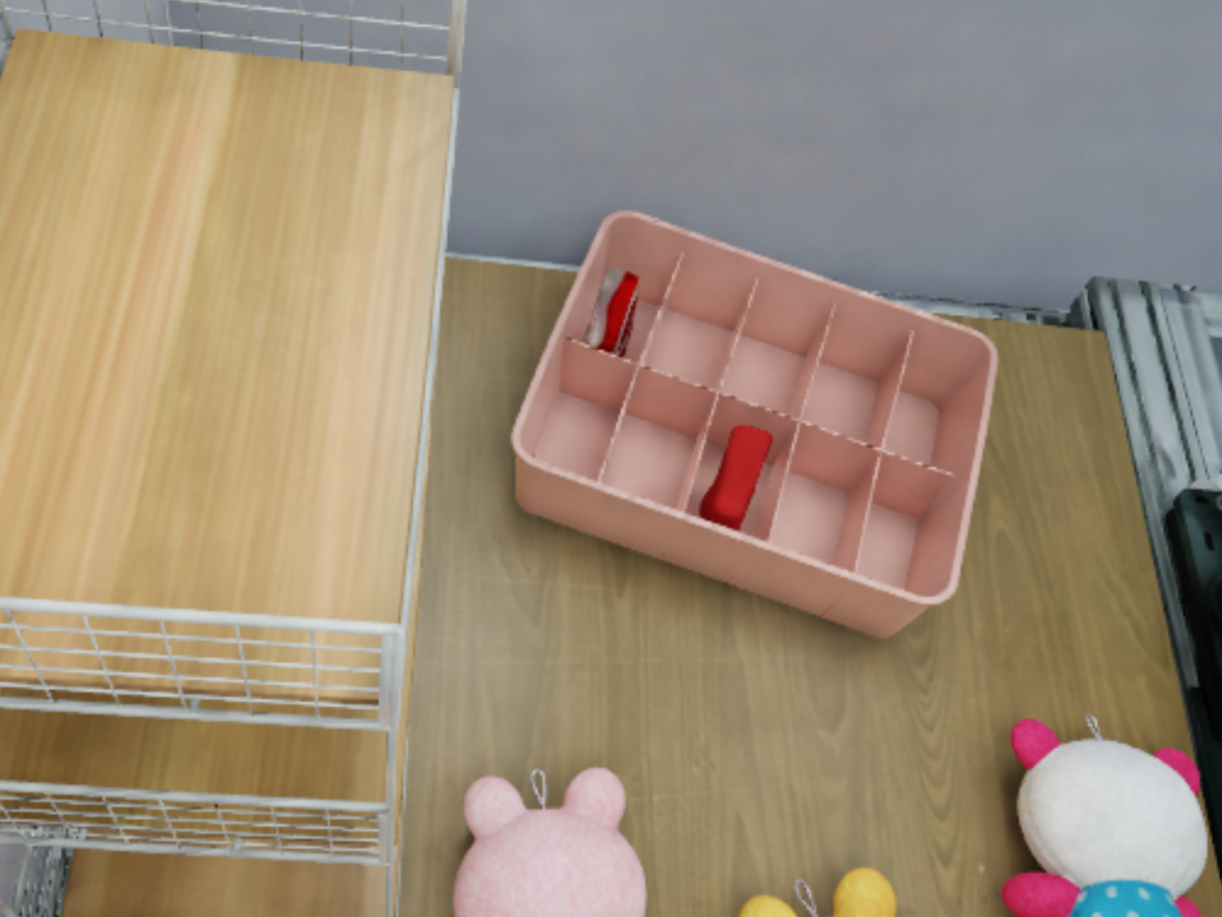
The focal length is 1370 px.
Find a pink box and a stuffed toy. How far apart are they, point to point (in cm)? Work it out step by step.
Pink box: at (861, 370), depth ≈ 106.3 cm
Stuffed toy: at (1127, 903), depth ≈ 81.0 cm
Offset in the image plane ≈ 35.1 cm
Depth offset = 106.3 - 81.0 = 25.3 cm
Distance = √(offset in the image plane² + depth offset²) = √(35.1² + 25.3²) = 43.3 cm
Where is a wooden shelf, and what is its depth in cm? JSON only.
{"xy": [167, 558], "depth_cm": 46.0}
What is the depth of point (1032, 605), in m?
0.988
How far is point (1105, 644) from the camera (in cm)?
97.9
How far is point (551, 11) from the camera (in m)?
0.920
